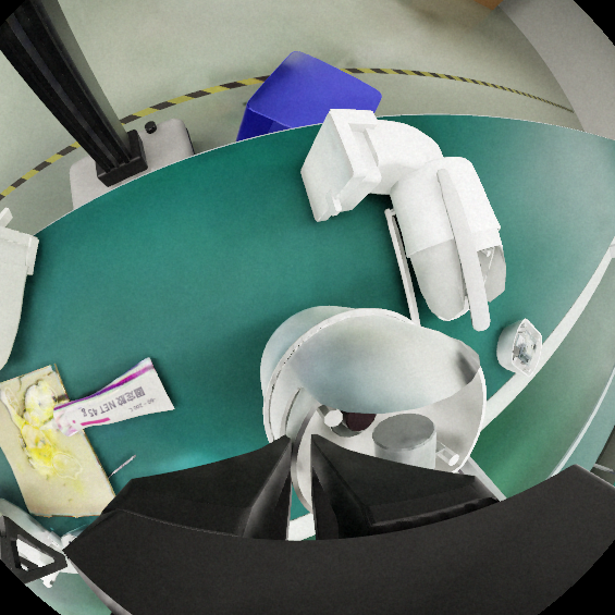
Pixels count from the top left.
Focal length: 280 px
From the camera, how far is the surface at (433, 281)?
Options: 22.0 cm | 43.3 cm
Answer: 22.0 cm
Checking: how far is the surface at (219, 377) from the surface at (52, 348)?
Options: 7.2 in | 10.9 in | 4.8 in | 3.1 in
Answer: 7.2 in
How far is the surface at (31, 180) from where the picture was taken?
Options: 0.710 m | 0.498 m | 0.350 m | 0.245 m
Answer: 0.710 m
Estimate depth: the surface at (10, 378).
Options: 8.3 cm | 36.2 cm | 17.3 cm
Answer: 17.3 cm
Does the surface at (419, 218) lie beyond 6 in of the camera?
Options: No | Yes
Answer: Yes
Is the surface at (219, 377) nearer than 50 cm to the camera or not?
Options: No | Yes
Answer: Yes
